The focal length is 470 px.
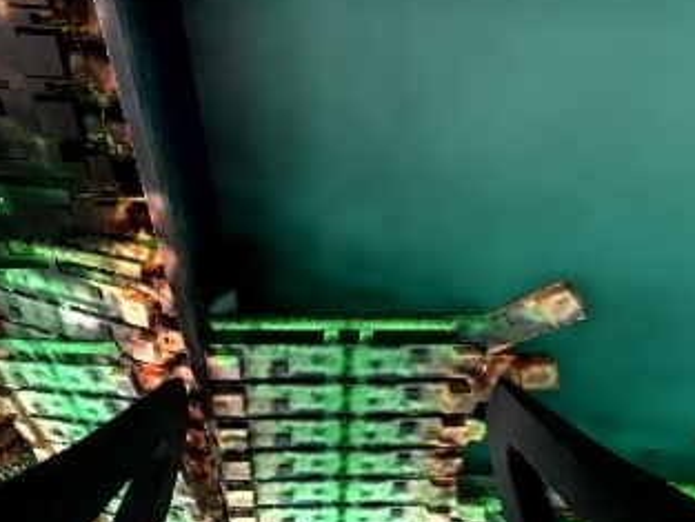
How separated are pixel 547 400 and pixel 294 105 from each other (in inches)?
3.56

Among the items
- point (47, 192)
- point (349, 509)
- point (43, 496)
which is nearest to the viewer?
point (43, 496)

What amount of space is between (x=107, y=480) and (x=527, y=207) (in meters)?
0.091

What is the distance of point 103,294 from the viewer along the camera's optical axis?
11.6 centimetres

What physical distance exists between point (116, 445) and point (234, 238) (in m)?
0.056

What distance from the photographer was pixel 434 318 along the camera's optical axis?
105 millimetres

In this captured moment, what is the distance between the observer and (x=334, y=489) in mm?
132

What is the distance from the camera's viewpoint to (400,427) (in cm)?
12.1

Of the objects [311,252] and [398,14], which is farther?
[311,252]

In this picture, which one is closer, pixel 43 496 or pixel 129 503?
pixel 43 496

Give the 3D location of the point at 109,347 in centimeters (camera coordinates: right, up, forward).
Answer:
(-6.1, -2.2, 12.0)

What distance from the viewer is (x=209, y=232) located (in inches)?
4.48

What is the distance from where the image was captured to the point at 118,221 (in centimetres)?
10.9

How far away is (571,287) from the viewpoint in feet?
0.315

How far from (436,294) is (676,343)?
5.0cm

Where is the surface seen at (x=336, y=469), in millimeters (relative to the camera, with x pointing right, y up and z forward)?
(-3, -58, 128)

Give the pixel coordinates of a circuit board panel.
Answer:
(289, 498)

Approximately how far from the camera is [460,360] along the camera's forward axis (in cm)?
10.9
